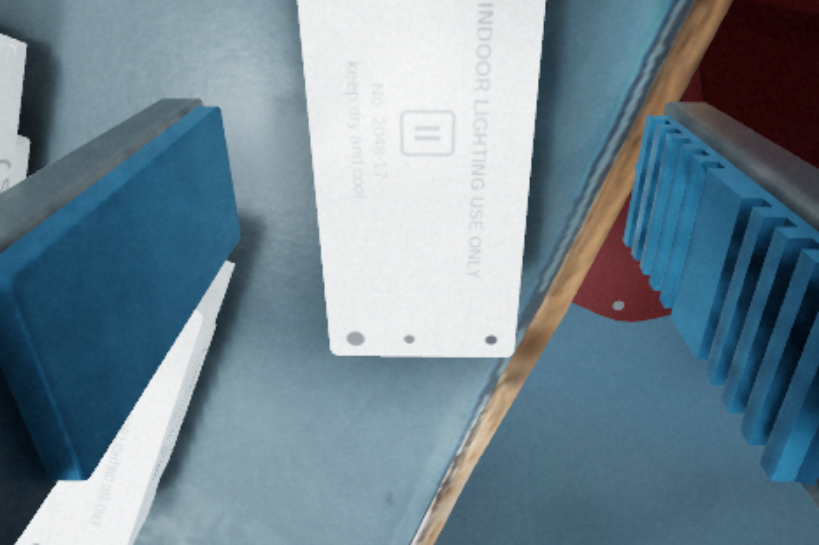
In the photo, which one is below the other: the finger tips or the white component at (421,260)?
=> In the photo, the white component at (421,260) is below the finger tips.
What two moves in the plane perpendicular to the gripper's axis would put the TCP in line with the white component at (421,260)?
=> Move the gripper 0.002 metres to the left and 0.021 metres down.
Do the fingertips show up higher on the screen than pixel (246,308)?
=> Yes.
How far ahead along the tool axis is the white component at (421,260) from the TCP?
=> Roughly 1 centimetre ahead of the tips.
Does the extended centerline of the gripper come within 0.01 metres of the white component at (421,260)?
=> no
